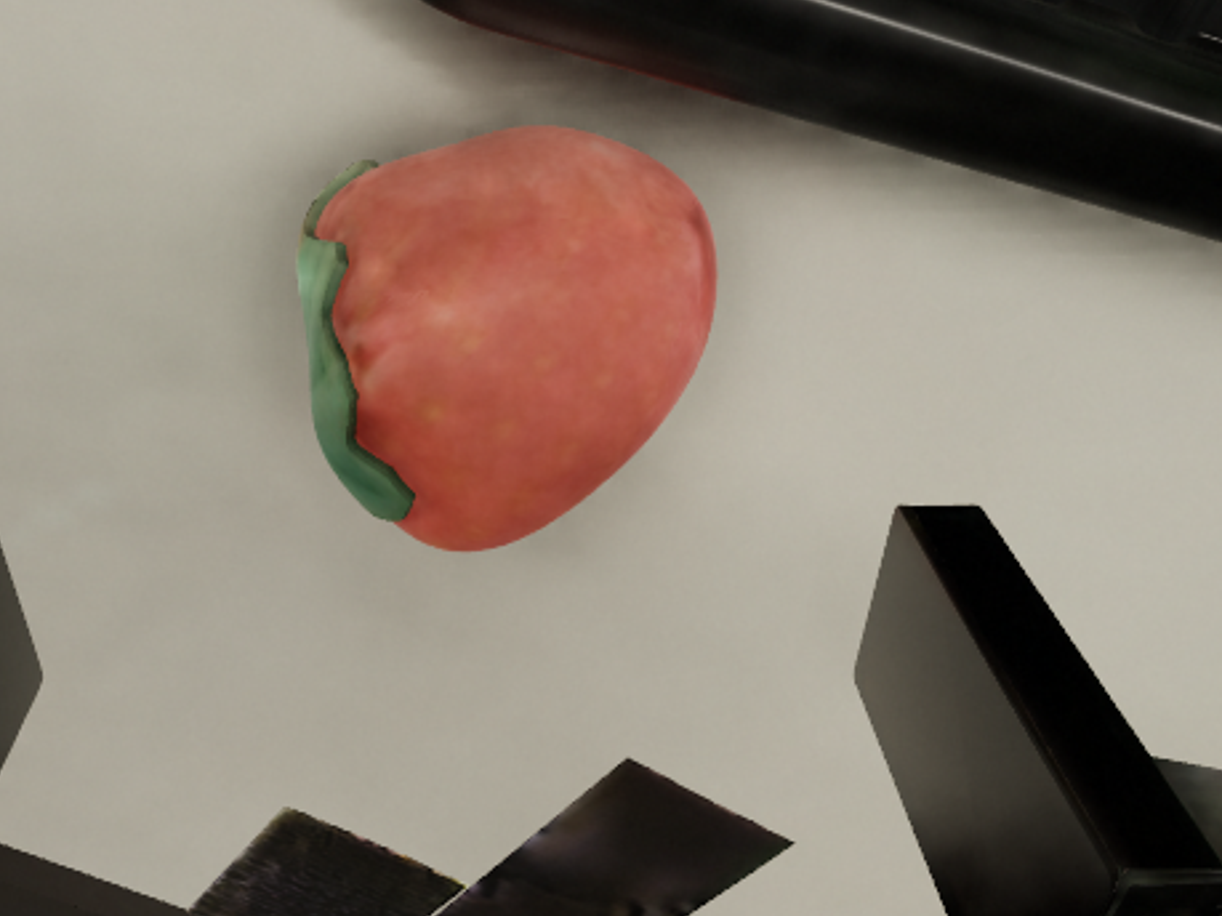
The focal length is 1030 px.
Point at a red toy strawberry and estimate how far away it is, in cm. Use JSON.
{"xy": [477, 272], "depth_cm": 11.4}
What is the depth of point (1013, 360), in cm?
16.6
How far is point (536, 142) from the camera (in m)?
0.127
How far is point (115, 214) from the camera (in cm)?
15.3
